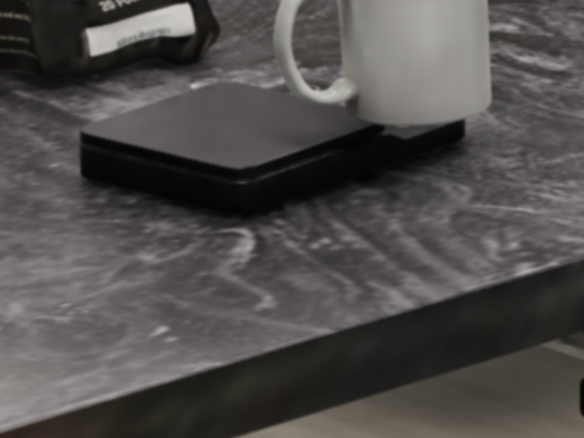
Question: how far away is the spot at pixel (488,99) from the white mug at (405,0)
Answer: Roughly 0.08 m.

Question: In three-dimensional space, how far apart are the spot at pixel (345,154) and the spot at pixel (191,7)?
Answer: Roughly 0.27 m.

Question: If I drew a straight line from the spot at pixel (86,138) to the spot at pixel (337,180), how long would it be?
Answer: Roughly 0.14 m.

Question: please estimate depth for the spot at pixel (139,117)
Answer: Roughly 3.07 m.

